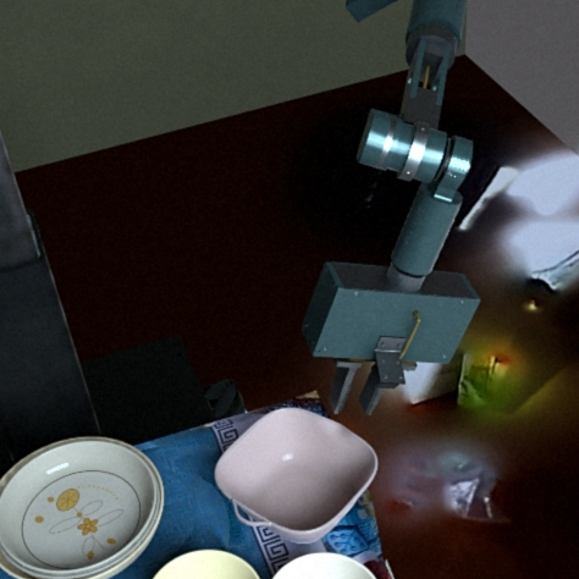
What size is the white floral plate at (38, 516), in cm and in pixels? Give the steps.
True size ≈ 18.3 cm
Opposite edges: (1, 545), (151, 470)
Size in pixels = √((151 - 1)² + (545 - 470)²) = 168 px
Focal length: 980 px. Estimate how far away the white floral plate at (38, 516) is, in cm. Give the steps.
Distance = focal length × true size / size in pixels = 980 × 18.3 / 168 = 106.8 cm
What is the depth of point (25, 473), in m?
1.136
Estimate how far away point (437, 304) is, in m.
0.941
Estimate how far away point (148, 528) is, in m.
1.053
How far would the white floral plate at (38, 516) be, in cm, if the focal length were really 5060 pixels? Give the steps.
Distance = focal length × true size / size in pixels = 5060 × 18.3 / 168 = 551.2 cm
